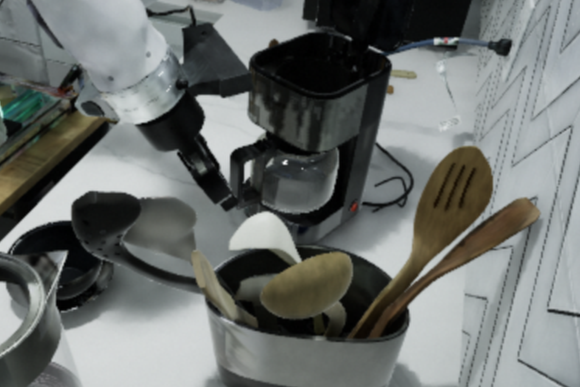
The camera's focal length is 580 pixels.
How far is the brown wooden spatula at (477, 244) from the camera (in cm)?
57.7
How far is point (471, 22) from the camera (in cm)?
156.3
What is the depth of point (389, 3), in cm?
75.2
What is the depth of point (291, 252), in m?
0.59
